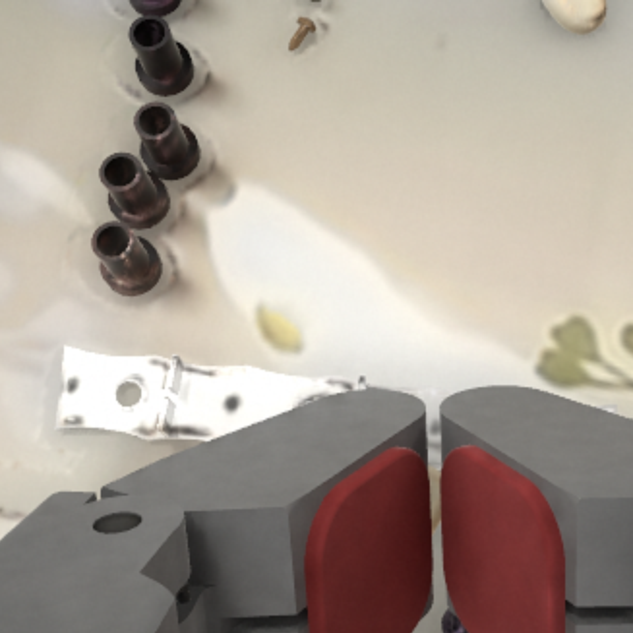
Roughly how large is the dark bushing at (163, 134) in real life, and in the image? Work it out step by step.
Physical span ≈ 1.6 cm
Endpoints: (150, 102), (180, 177)
Span in pixels = √((180 - 150)² + (177 - 102)²) = 81 px
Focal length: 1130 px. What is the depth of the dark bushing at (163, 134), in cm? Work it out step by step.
Distance = focal length × physical span / span in pixels = 1130 × 1.6 / 81 = 22.3 cm
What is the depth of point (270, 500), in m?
0.146
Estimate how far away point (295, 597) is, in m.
0.148
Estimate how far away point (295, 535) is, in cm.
14.7
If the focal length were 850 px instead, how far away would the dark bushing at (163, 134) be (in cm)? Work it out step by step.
Distance = focal length × physical span / span in pixels = 850 × 1.6 / 81 = 16.8 cm
